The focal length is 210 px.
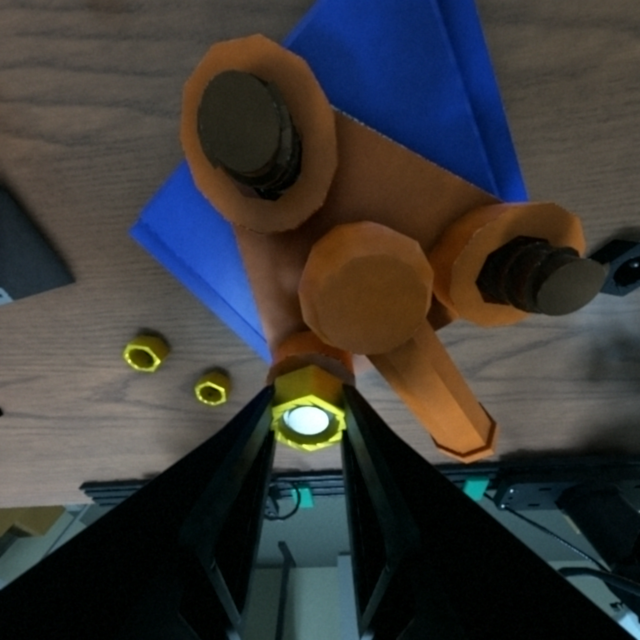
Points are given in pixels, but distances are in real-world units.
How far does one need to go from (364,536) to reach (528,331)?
0.235 meters

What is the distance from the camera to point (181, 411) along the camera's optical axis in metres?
0.256

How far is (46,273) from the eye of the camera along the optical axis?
165 millimetres

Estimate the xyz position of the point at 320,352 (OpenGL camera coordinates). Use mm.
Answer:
(0, -14, -91)

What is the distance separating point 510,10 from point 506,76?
2.6 cm

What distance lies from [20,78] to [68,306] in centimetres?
15.5

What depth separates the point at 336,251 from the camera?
0.061 m

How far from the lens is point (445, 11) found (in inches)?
3.14

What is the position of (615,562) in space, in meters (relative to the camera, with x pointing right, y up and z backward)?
(0.306, -0.251, -0.223)

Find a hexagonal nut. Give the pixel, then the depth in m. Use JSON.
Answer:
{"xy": [309, 379], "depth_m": 0.080}

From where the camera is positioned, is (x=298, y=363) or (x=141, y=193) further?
(x=141, y=193)

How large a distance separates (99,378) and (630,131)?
480 millimetres

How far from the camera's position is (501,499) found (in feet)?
0.925

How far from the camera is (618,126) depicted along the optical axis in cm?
13.3

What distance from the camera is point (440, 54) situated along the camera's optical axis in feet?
0.263

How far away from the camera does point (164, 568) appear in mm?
29

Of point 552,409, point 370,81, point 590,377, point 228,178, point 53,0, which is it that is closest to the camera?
point 228,178

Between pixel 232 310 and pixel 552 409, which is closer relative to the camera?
pixel 232 310

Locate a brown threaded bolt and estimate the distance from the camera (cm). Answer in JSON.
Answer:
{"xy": [545, 279], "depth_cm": 5.7}
